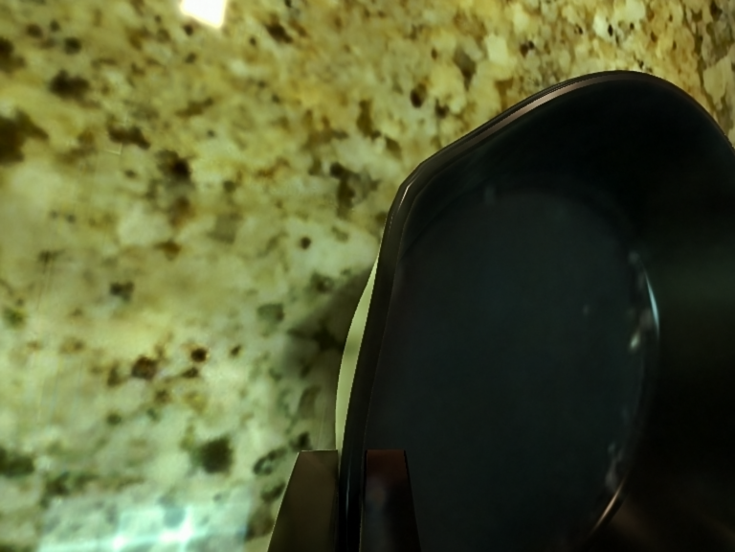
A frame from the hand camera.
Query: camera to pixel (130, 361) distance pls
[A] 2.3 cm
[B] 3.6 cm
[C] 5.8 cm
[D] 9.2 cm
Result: D
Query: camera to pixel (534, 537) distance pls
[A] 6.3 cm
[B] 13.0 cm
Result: B
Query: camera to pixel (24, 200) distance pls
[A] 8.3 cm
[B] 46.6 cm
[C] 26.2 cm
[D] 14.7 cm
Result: A
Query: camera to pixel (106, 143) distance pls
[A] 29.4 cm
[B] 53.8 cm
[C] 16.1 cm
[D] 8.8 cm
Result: D
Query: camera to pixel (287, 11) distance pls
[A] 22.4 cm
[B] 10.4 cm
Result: B
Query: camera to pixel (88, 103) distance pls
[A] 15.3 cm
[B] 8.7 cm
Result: B
